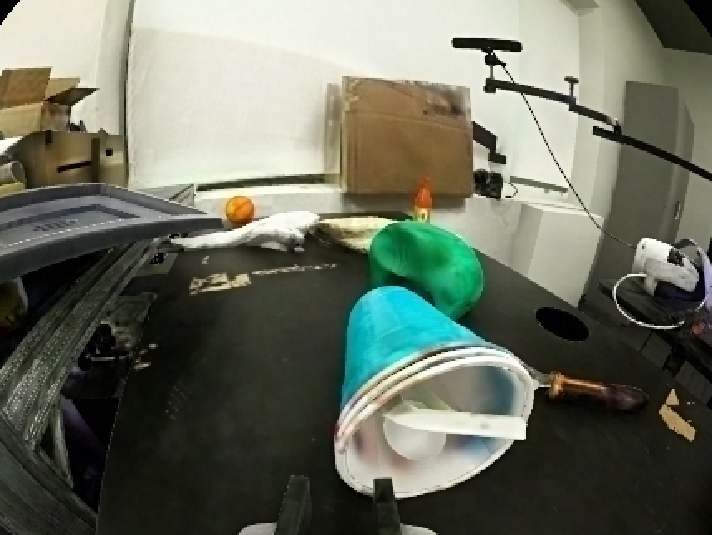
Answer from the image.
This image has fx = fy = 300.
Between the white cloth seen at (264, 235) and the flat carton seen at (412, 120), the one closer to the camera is the white cloth.
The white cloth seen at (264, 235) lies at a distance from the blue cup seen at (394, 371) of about 365 millimeters.
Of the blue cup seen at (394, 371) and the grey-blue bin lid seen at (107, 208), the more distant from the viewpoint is the grey-blue bin lid.
